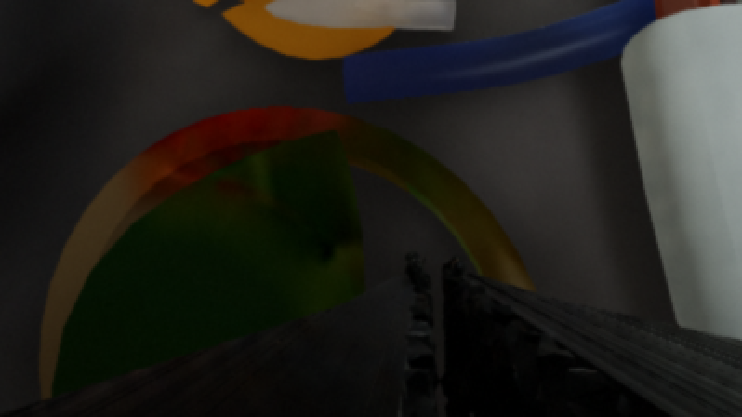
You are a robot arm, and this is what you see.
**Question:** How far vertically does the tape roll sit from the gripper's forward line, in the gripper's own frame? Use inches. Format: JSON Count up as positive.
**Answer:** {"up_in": 1.0}

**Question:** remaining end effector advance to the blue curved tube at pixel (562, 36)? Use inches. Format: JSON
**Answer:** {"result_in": 1.2}

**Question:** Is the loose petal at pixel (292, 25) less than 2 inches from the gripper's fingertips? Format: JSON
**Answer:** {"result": false}

